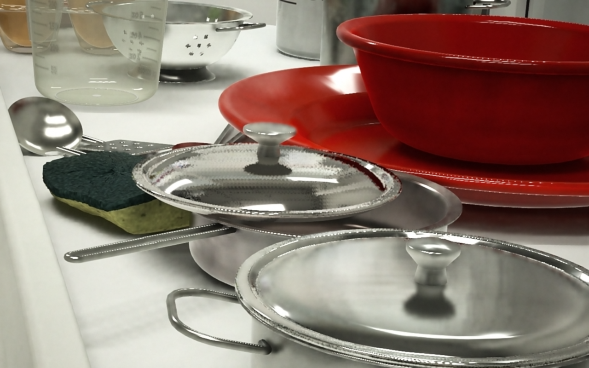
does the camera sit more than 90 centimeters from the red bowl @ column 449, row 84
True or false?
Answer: false
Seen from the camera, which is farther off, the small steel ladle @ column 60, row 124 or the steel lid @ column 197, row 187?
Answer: small steel ladle
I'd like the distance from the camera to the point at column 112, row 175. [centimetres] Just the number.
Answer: 50.4
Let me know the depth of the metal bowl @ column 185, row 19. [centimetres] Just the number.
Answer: 82.8
